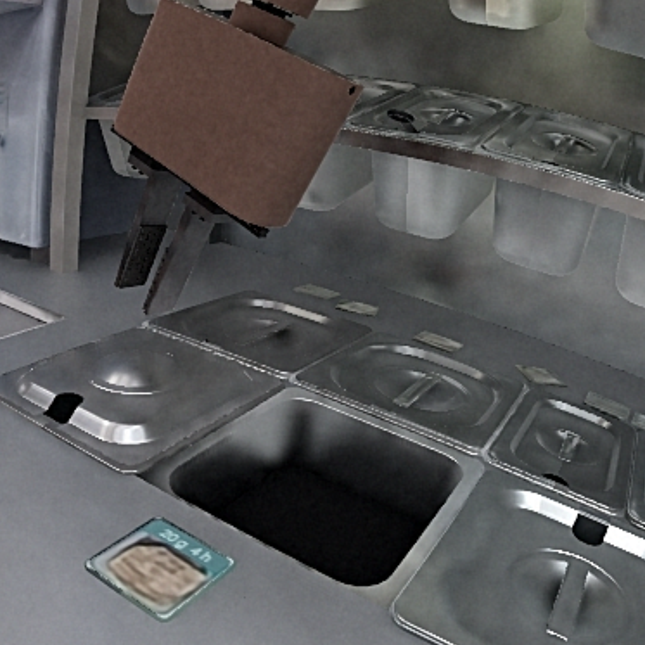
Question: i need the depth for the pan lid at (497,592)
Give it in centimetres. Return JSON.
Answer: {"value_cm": 28.4}

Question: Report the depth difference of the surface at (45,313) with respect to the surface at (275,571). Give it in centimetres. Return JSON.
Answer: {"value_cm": 28.5}

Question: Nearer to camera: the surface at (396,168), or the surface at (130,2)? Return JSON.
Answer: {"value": "surface at (396,168)"}

